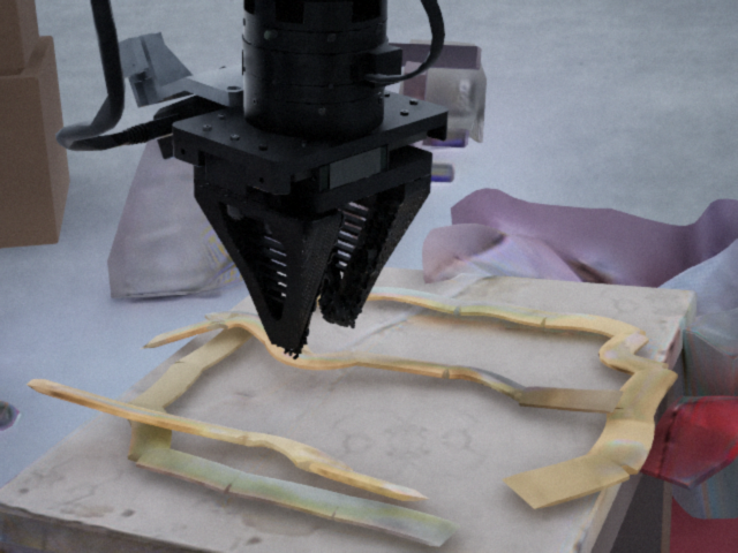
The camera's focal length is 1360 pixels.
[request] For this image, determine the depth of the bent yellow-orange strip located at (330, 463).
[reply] Around 0.610m
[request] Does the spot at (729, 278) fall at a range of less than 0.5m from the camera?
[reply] No
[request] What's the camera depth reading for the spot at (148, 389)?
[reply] Around 0.693m
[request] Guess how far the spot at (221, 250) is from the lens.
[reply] Around 2.051m
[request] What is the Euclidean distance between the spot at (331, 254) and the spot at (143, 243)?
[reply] Around 1.497m
